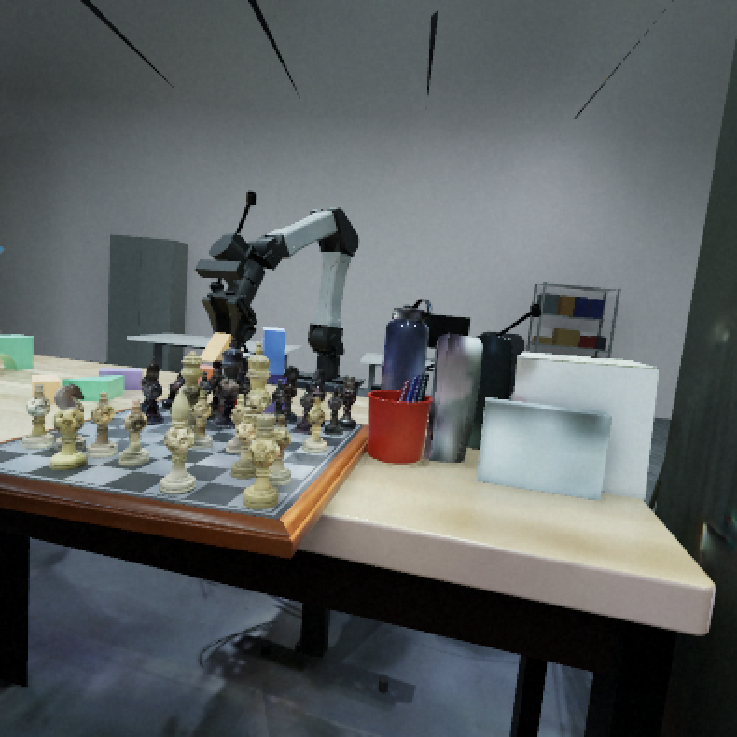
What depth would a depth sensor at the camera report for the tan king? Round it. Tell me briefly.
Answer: Roughly 0.55 m.
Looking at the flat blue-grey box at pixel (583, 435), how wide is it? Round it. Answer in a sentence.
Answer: I'd say 0.14 m.
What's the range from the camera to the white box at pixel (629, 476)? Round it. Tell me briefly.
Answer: Around 0.54 m.
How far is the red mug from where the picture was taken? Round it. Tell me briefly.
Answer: About 0.58 m from the camera.
